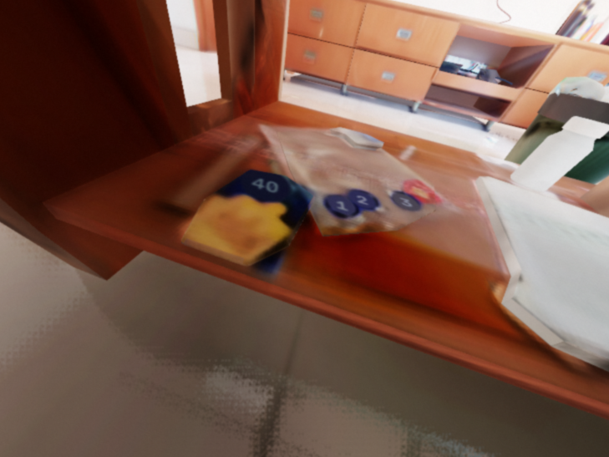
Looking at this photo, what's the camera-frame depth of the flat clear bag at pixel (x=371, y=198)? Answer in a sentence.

Seen from the camera, the flat clear bag at pixel (x=371, y=198) lies at a depth of 245 mm.

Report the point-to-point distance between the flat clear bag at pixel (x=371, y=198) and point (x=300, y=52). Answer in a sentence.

Going straight from the flat clear bag at pixel (x=371, y=198) to point (x=300, y=52) covers 1544 mm.

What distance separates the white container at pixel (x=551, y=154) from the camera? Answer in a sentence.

The camera's distance to the white container at pixel (x=551, y=154) comes out to 338 mm.

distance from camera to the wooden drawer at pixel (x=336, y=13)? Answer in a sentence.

The wooden drawer at pixel (x=336, y=13) lies at roughly 1153 mm from the camera.

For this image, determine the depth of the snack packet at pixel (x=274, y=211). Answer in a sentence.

The distance from the camera to the snack packet at pixel (x=274, y=211) is 184 mm.

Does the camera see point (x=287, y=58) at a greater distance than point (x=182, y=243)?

Yep.

